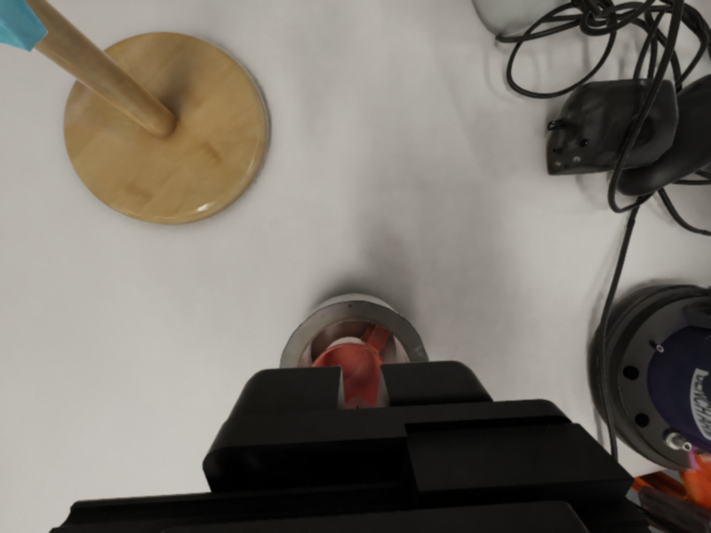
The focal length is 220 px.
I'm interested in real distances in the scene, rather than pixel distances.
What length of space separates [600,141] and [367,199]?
174mm

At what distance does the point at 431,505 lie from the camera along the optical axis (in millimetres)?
30

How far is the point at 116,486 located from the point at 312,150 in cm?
33.4

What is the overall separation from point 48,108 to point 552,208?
1.506 feet

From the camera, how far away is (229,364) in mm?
194

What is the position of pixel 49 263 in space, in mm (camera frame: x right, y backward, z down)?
(-264, -192, -3)

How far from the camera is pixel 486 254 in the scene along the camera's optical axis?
0.203 metres

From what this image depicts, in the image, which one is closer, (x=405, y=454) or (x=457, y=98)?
(x=405, y=454)

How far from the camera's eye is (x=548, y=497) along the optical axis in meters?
0.030

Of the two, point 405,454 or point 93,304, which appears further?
point 93,304

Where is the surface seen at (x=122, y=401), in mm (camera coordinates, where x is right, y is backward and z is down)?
(-199, -191, 115)

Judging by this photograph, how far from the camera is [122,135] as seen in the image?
0.183 m

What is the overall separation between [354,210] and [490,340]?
6.69 inches

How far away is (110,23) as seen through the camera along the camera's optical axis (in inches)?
7.85

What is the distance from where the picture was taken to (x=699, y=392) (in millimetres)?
158

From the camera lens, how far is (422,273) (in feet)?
0.660
